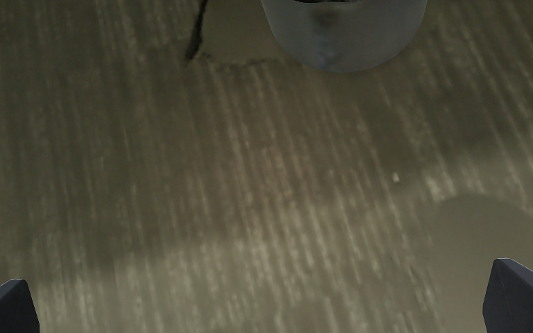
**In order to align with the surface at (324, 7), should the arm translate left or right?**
Right.

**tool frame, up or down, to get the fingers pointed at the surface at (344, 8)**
Down.

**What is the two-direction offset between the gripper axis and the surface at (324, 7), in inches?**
Right by 2.3 in / down by 2.9 in.

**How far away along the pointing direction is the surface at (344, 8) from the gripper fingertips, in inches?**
16.9 in.

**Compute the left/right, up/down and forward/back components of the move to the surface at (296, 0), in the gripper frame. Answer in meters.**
Right by 0.033 m / down by 0.066 m / forward by 0.427 m.

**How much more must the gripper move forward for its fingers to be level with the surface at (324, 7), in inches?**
17.0 in.

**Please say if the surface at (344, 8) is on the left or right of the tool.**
Right.

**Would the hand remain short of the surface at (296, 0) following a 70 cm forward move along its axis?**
No.

